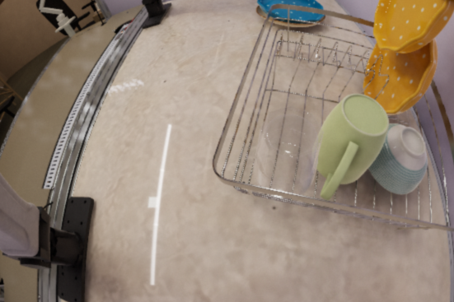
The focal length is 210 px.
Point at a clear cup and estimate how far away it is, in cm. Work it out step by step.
Location: (287, 141)
Edge pixels: (257, 143), (318, 154)
Size in the image = sqrt((318 - 257)**2 + (154 - 143)**2) = 62 px
Actual size ~ 6.3 cm
Depth = focal length * actual size / size in the image = 210 * 6.3 / 62 = 21.3 cm
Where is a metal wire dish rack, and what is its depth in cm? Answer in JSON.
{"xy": [434, 226], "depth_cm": 15.0}
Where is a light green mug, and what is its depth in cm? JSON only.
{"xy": [348, 124], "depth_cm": 18.2}
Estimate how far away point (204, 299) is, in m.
0.257
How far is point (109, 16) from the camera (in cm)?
71.0
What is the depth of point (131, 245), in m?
0.298
